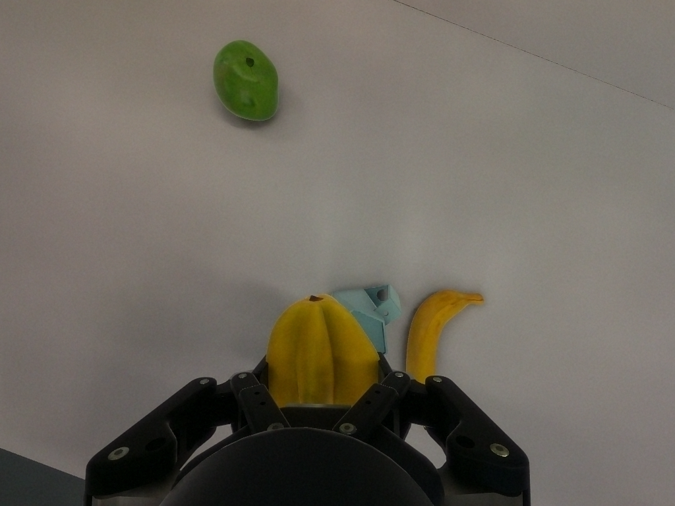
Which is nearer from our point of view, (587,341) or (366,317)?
(366,317)

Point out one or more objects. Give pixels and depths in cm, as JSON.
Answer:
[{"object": "green fruit", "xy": [254, 98], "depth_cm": 29.8}, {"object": "yellow banana", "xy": [439, 306], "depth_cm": 32.1}]

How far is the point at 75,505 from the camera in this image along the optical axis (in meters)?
1.061

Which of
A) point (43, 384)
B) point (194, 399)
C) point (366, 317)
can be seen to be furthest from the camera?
point (43, 384)

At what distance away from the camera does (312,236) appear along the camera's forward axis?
35.0 centimetres

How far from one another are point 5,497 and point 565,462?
2057 millimetres

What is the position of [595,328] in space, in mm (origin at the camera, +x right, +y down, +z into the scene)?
(376, 110, 353)

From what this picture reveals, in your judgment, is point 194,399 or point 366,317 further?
point 366,317

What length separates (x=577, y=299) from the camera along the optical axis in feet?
1.161

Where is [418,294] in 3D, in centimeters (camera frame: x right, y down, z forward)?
(11.8, 6.0, 35.0)

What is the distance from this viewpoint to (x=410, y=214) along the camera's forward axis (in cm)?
35.4

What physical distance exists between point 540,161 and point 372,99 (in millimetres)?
264

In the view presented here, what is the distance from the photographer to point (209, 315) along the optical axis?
34.5 centimetres

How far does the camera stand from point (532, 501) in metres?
0.345

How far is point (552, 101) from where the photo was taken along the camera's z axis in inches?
14.24

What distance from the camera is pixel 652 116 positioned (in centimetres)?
36.4

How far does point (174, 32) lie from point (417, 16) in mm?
360

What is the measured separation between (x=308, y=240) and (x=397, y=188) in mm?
151
